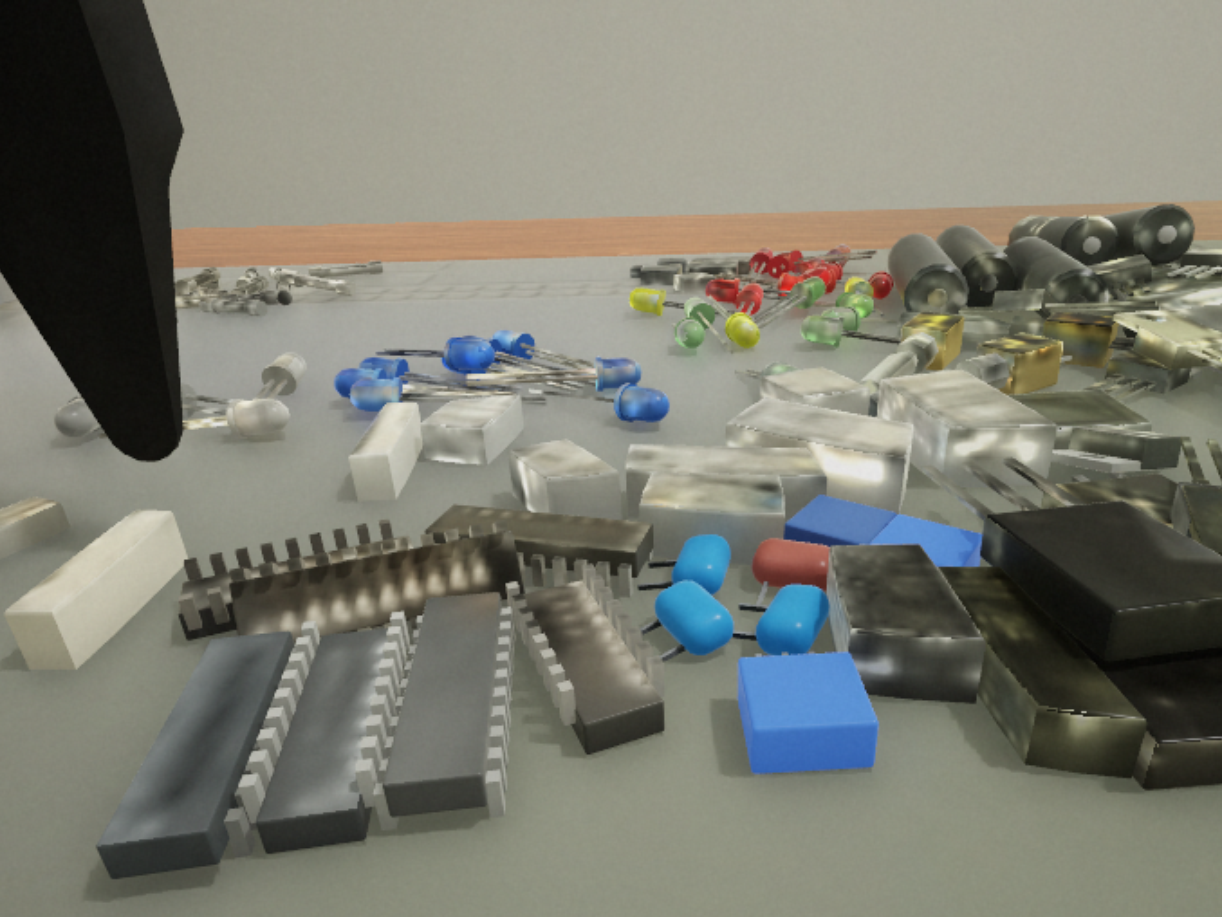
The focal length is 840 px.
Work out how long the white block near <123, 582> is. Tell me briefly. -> Best guess, 22 millimeters.
